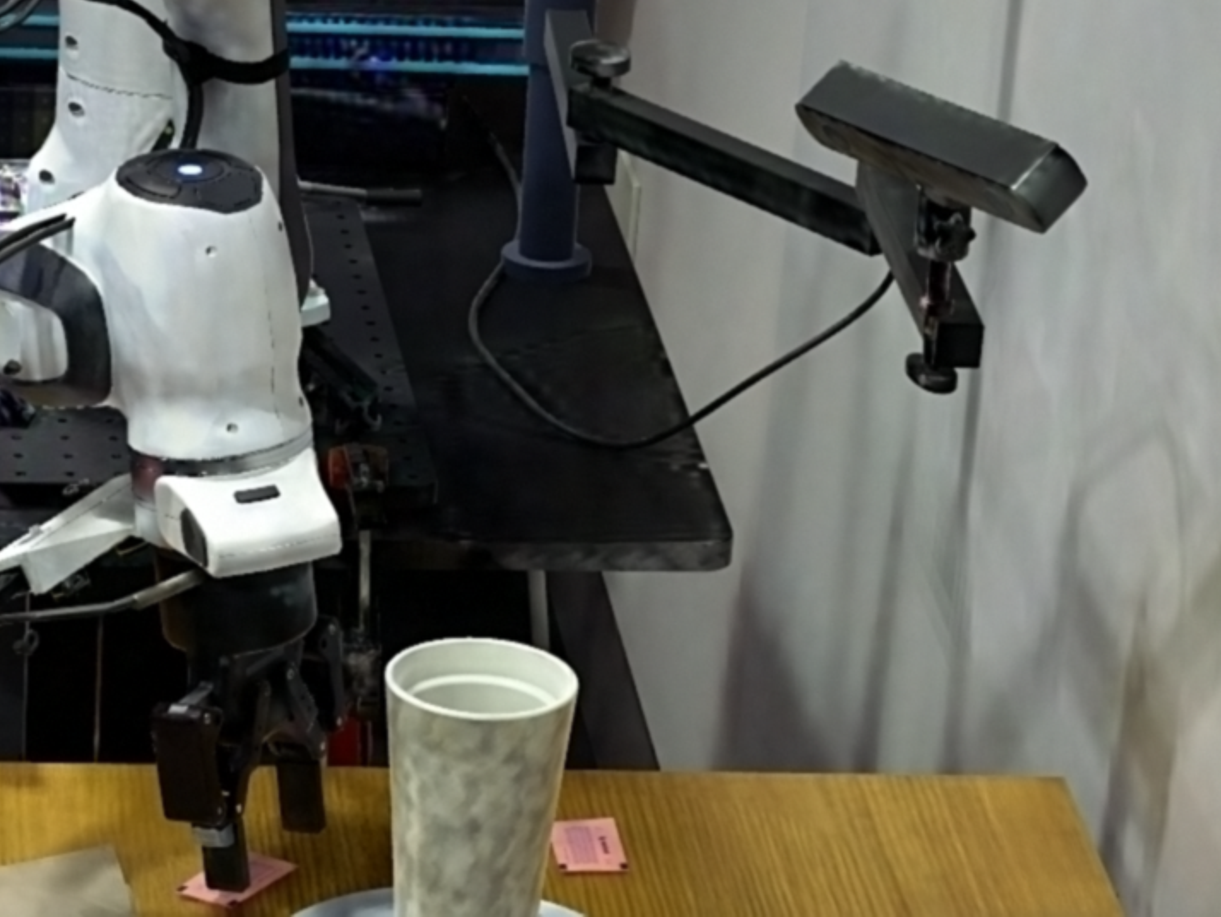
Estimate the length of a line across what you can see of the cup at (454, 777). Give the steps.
Real span ≈ 8.0 cm
Edges: (389, 777), (562, 777)
Span in pixels = 562 - 389 = 173 px
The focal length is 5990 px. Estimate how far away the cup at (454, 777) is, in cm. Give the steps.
Distance from the camera = focal length × real span / span in pixels = 5990 × 8.0 / 173 = 277.0 cm
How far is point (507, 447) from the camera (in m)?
3.194
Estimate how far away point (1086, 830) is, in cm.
303.0
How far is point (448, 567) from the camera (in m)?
3.070
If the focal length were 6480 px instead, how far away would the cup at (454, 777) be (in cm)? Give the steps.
Distance from the camera = focal length × real span / span in pixels = 6480 × 8.0 / 173 = 299.7 cm
